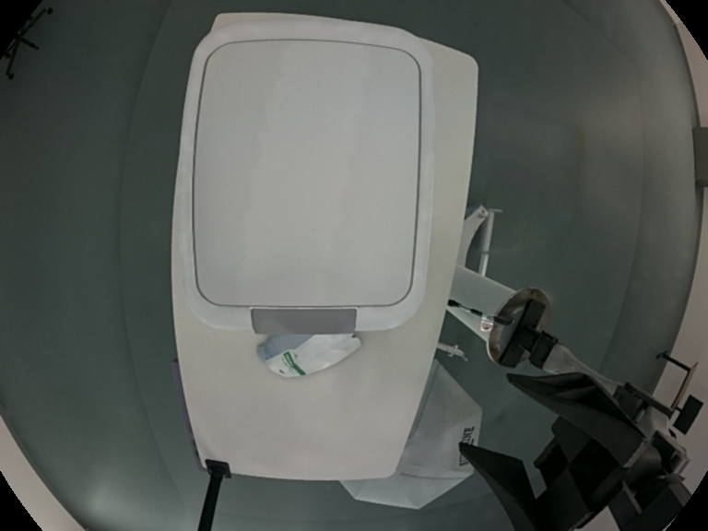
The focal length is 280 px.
Which has the lower depth value, pixel 230,194 or pixel 359,493? Tell me briefly.
That would be pixel 230,194.
The white trash can at 323,247 — depth? Tell me briefly.
The depth is 186 millimeters.
Say which is more distant from the camera: pixel 418,198 or pixel 119,185. Tell me briefly.
The farther one is pixel 119,185.
From the viewpoint of this shot, is pixel 101,183 under 600 millimeters away?
Nope.
Which is nearer to us in this shot, pixel 69,231 or pixel 324,69? Tell me briefly.
Pixel 324,69 is in front.
Report the point-to-point distance between the white trash can at 323,247 and pixel 101,183. Tell me briefly.
Best guess: 1621 millimeters.
Say how far pixel 69,231 is from pixel 359,493. Tell me briefly.
Roughly 2186 millimeters.
